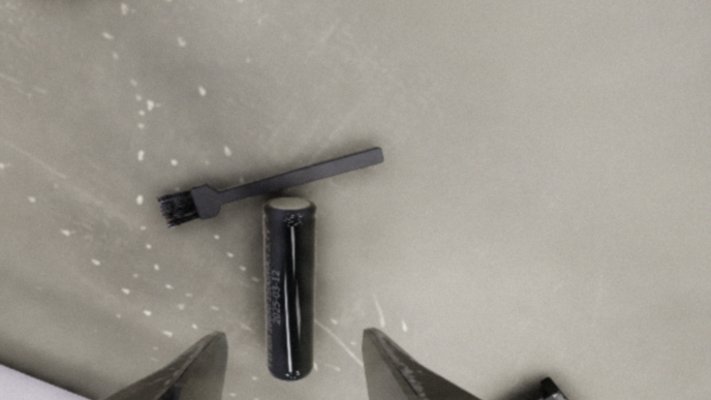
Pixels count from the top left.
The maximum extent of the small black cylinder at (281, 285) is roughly 2.7 inches.
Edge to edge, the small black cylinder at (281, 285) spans 0.7 inches.
